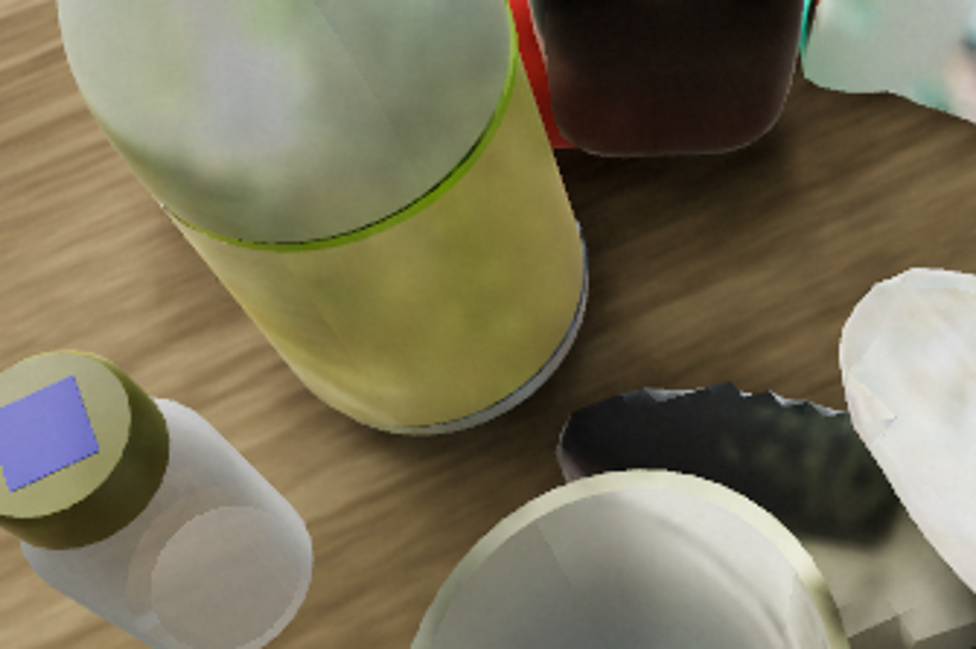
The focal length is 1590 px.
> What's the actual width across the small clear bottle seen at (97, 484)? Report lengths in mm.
41 millimeters
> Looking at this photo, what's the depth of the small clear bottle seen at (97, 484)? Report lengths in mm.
266 millimeters
